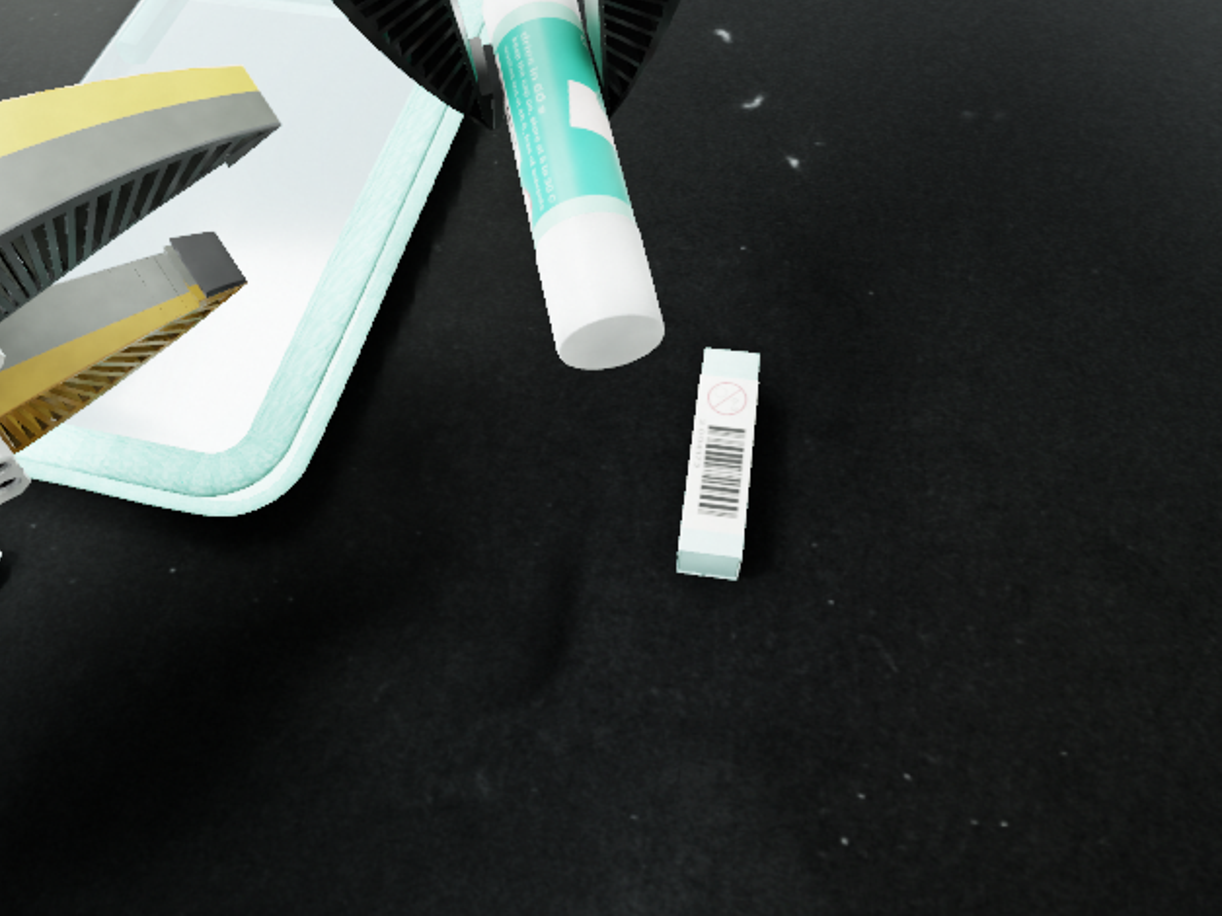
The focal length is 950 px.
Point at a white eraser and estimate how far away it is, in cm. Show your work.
Location: (724, 466)
Edge pixels: (707, 576), (732, 351)
Size in pixels = √((732 − 707)² + (576 − 351)²) = 226 px
Physical size ≈ 6.0 cm
Depth = focal length × physical size / size in pixels = 950 × 6.0 / 226 = 25.2 cm
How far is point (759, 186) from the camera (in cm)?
29.9
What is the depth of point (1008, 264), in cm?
27.9
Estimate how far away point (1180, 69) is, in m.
0.32
